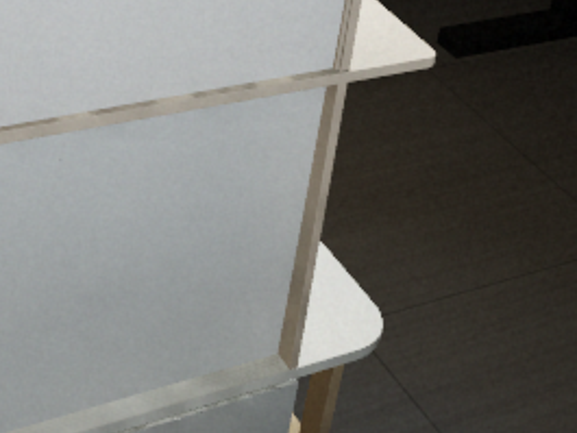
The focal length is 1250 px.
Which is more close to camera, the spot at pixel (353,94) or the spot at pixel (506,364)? the spot at pixel (506,364)
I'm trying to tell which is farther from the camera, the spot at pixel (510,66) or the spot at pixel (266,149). the spot at pixel (510,66)
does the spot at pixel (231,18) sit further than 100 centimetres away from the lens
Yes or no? no
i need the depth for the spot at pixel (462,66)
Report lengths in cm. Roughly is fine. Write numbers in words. two hundred fifty-four centimetres
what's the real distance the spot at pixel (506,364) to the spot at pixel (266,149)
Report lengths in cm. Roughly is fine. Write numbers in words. one hundred nine centimetres
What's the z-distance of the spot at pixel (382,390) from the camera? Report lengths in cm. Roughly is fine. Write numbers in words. one hundred seventy-six centimetres
